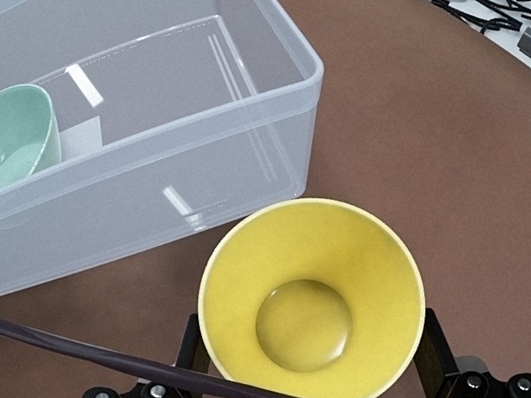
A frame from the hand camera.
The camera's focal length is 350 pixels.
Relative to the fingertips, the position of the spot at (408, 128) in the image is higher.
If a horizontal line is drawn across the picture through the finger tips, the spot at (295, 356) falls below it.
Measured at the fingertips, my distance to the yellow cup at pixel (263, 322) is 47 mm.
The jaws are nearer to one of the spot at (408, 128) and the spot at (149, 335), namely the spot at (149, 335).
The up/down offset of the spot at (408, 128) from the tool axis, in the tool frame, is 49 mm up.
